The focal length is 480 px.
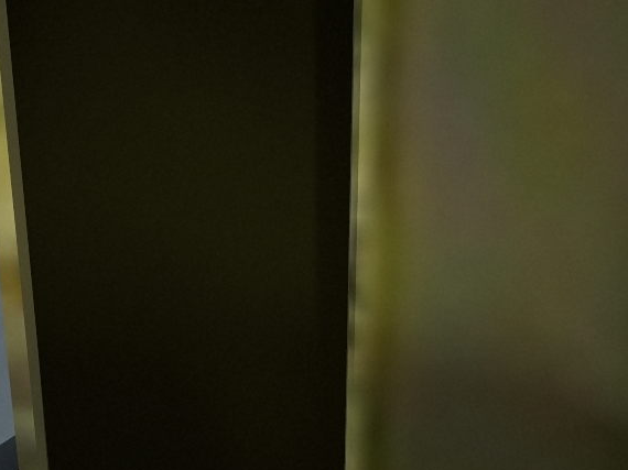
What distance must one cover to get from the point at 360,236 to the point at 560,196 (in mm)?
21

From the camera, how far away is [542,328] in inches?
2.02

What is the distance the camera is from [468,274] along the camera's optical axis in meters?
0.050

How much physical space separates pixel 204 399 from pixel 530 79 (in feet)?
0.159

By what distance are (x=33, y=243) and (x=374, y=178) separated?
3.7cm

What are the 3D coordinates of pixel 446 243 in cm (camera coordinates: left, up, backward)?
(-1.4, -0.1, -4.9)

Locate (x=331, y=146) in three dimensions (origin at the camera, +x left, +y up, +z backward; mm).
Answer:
(-2, 9, -51)

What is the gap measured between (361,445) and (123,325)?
0.097 ft

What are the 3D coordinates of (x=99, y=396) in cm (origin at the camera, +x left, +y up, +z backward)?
(2.4, -1.8, -5.4)

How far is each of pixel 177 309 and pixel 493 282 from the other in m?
0.034

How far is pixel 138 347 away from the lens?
0.176 ft

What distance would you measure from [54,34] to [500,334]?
55mm

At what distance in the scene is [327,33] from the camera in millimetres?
49

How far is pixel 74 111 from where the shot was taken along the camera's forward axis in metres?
0.049

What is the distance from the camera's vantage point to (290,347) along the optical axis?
54 millimetres

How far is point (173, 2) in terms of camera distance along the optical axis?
4.7cm

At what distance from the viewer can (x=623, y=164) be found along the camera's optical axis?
0.048 m

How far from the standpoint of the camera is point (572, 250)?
0.163 feet
